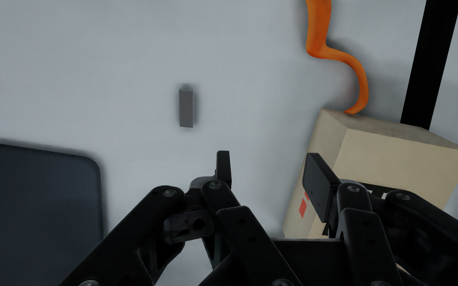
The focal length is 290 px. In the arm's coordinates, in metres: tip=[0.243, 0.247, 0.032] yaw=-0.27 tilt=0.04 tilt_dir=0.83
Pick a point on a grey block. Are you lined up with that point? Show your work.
Grey block: at (187, 113)
Where the gripper would land: (247, 115)
Gap right in the image ≈ -0.054 m
Gap up in the image ≈ 0.002 m
Image right, in the arm's axes = (cos(yaw), sin(yaw)) = (cos(-0.27), sin(-0.27)) = (0.964, -0.267)
Image up, in the arm's axes = (-sin(yaw), cos(yaw)) = (0.267, 0.964)
Move = gap right × image right + gap up × image up = -0.054 × (0.964, -0.267) + 0.002 × (0.267, 0.964) = (-0.052, 0.016) m
New position = tip + move = (0.243, 0.247) + (-0.052, 0.016) = (0.191, 0.263) m
Distance to move = √((-0.052)² + 0.016²) = 0.054 m
Lined up (within 0.02 m)? 0.054 ≥ 0.02, so no
